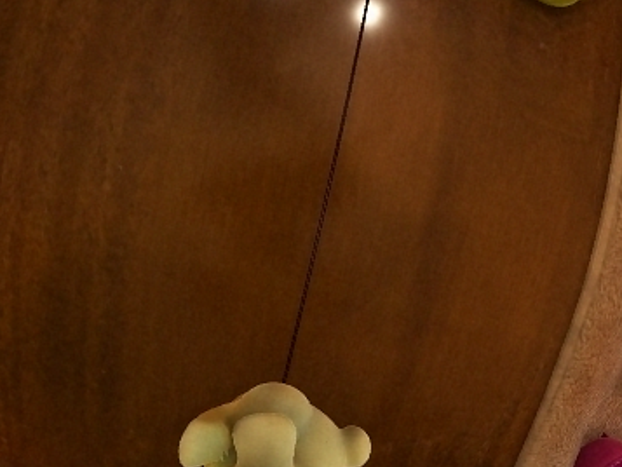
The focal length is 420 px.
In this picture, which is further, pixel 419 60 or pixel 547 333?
pixel 547 333

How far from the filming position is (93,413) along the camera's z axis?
0.167m

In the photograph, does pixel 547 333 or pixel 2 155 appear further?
pixel 547 333

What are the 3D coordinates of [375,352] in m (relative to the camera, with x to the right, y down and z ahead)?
(0.029, 0.052, 0.174)

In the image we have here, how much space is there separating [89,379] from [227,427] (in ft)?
0.323

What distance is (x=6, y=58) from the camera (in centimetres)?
14.3

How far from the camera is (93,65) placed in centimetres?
14.8

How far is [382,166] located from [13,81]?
16.8cm

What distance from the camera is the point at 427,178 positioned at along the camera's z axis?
0.166 m

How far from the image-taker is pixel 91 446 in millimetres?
170

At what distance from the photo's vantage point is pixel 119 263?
0.525 ft

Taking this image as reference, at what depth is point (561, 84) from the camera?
16.6 centimetres

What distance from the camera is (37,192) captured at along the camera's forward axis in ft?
0.501

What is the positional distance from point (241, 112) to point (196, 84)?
0.022m

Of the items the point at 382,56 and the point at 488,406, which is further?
the point at 488,406

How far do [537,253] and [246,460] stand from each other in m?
0.157

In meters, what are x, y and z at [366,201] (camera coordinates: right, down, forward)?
(0.022, -0.013, 0.165)
